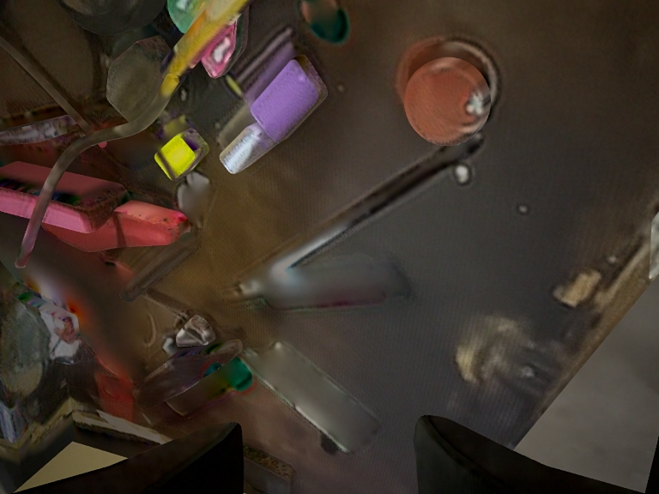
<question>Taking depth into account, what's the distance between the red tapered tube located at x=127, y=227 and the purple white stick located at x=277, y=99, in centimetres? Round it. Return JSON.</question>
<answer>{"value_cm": 13}</answer>
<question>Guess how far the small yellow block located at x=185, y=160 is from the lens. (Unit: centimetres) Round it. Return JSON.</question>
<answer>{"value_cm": 32}</answer>
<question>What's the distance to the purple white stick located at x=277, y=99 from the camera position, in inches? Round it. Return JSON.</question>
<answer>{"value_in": 11}</answer>
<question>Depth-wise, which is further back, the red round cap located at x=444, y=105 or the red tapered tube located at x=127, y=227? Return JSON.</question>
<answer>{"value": "red tapered tube"}</answer>
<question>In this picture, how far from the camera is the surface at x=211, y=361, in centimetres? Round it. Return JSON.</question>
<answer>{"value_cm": 38}</answer>
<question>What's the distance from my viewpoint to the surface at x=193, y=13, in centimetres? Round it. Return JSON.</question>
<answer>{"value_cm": 28}</answer>
